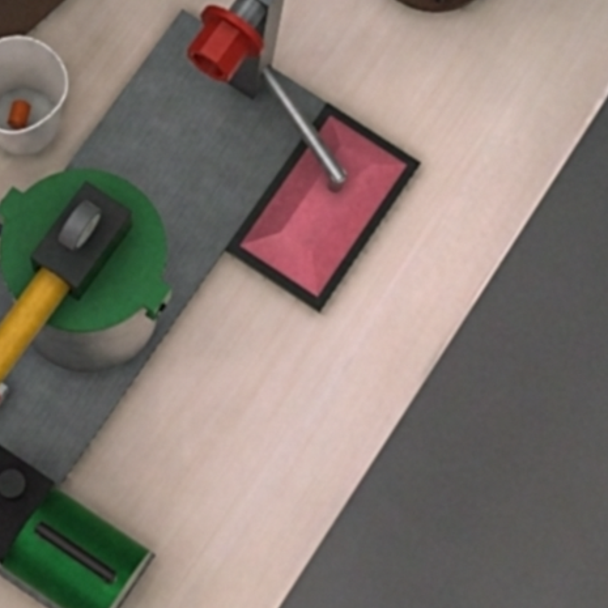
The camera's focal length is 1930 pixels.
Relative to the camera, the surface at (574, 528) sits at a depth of 2.09m.
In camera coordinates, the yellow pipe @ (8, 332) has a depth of 1.27m.
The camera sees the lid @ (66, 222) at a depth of 1.24m.
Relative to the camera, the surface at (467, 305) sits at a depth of 1.50m.
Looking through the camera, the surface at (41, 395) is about 1.45m away.
